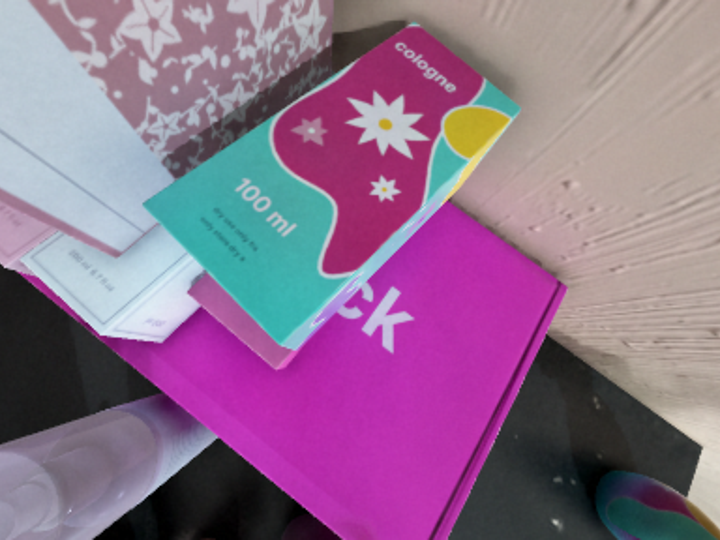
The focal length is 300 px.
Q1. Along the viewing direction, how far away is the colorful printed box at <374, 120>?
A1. 116 mm

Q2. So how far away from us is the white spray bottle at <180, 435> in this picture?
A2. 178 mm

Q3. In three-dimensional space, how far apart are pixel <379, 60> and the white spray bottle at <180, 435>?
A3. 225 mm

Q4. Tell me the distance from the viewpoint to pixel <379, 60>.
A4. 126 mm

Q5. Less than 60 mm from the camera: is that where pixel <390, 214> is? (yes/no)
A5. no

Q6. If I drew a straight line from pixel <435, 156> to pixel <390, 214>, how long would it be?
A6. 32 mm

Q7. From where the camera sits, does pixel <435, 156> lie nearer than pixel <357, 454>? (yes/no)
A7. yes

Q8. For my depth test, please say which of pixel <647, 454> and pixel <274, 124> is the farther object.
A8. pixel <647, 454>

